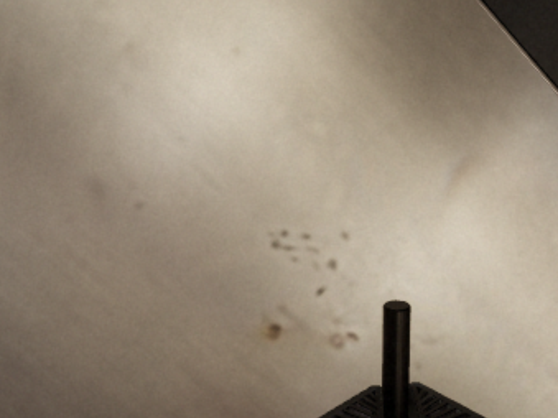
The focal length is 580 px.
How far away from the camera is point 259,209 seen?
256mm

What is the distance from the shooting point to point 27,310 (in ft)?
0.92

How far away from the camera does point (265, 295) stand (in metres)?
0.27

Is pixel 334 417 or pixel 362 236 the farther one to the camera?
pixel 362 236

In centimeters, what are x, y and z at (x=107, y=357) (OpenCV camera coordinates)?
(-7.8, 6.9, 28.2)

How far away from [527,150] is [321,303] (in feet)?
0.37

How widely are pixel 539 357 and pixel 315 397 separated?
4.18 inches

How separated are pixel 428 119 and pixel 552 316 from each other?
107 mm

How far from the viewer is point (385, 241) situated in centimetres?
25.2

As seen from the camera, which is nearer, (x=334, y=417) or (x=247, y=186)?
(x=334, y=417)

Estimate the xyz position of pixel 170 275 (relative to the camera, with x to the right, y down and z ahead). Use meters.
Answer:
(-0.047, 0.030, 0.269)

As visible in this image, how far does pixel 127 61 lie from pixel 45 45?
33 millimetres

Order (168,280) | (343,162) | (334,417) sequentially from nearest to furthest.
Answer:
(334,417) → (343,162) → (168,280)

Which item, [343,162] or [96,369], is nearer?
[343,162]

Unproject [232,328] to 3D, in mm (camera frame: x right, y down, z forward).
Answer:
(-20, 55, 271)

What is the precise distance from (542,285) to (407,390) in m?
0.12

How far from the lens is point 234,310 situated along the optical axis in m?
0.27

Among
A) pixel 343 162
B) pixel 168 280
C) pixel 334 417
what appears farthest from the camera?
pixel 168 280

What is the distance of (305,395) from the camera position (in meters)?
0.28

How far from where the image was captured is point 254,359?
10.76 inches

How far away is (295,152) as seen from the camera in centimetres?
24.8

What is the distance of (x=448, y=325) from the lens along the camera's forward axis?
0.845 ft

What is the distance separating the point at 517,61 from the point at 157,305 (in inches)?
7.42
